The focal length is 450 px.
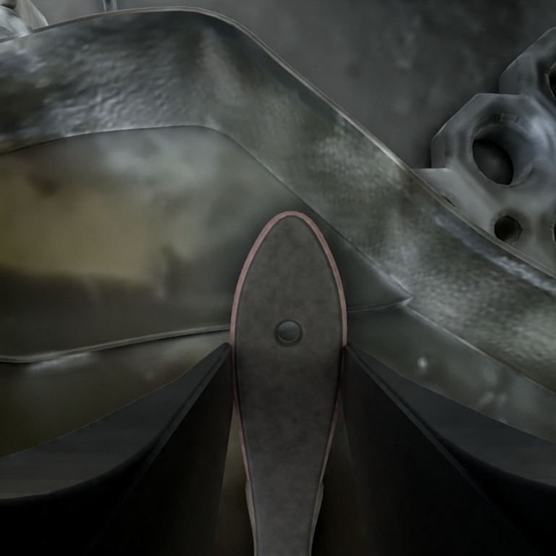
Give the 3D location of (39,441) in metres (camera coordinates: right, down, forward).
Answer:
(-0.074, 0.050, 0.139)

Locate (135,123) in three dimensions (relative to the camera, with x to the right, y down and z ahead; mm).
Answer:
(-44, -48, 139)

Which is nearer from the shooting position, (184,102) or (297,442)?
(297,442)

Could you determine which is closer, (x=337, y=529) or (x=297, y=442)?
(x=297, y=442)

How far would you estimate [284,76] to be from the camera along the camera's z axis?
113mm

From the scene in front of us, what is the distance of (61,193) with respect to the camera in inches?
5.47

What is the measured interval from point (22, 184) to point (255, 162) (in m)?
0.072

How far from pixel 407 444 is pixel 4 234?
0.132 metres

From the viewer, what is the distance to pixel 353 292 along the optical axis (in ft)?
0.445

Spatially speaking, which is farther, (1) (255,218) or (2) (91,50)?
(1) (255,218)

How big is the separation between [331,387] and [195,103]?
92mm

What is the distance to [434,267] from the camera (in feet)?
0.406

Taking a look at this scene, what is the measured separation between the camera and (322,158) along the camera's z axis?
0.408ft

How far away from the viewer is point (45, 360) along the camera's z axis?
141mm

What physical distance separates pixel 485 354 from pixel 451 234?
0.048 meters

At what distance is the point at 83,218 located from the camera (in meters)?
0.138

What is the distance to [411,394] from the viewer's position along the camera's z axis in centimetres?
7.3
